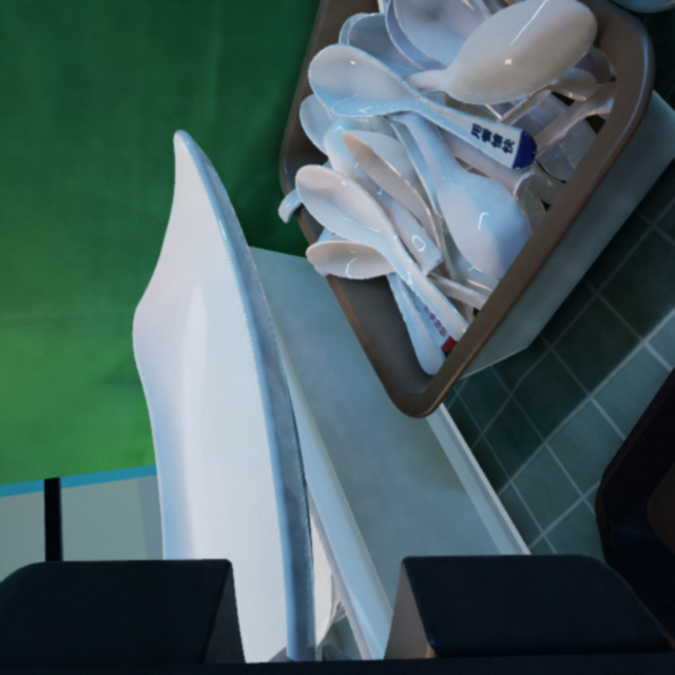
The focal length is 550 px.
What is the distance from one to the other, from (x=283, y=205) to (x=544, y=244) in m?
0.272

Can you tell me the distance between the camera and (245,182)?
0.526 m

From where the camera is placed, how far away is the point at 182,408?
32.6 cm

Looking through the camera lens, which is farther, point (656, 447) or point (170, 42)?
point (170, 42)

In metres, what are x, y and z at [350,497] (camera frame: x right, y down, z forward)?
(0.008, 0.101, 0.345)

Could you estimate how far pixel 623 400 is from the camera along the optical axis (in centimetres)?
30.7

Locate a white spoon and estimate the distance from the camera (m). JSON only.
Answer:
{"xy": [353, 78], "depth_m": 0.345}

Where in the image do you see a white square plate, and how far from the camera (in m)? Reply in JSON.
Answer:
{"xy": [246, 446], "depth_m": 0.203}

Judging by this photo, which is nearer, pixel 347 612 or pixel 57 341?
pixel 347 612

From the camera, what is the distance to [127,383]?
682 mm

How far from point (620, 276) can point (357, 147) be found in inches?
6.75

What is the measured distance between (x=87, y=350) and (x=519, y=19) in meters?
0.556

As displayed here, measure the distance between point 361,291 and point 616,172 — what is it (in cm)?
19.0

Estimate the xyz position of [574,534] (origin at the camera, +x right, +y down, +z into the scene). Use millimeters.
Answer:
(147, 122, 340)

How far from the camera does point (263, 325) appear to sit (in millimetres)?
145

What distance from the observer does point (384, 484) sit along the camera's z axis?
364 millimetres

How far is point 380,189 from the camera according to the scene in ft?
1.167

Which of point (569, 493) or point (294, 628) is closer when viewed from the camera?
point (294, 628)

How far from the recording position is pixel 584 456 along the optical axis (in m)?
0.329
